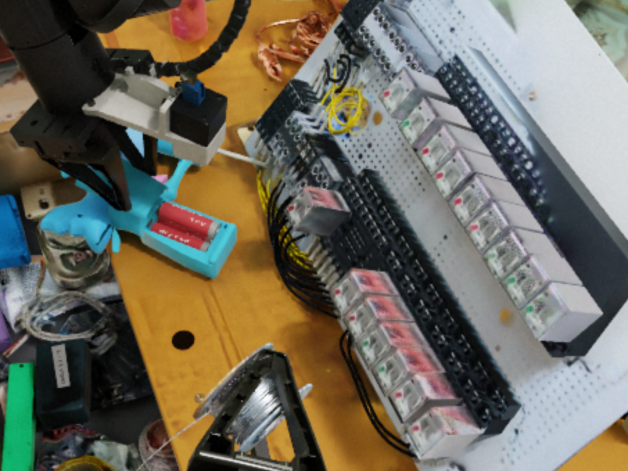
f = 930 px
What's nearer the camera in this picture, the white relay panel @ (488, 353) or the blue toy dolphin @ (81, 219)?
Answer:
the white relay panel
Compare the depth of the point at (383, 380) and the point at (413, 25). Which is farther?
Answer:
the point at (413, 25)
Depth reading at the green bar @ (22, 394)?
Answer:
about 81.4 cm
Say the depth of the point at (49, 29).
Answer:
about 61.0 cm
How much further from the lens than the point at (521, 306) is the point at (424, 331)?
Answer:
about 9.6 cm
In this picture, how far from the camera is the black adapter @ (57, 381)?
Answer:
about 80.2 cm
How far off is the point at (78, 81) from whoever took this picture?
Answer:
about 63.7 cm
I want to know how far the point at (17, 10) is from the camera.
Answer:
about 59.6 cm
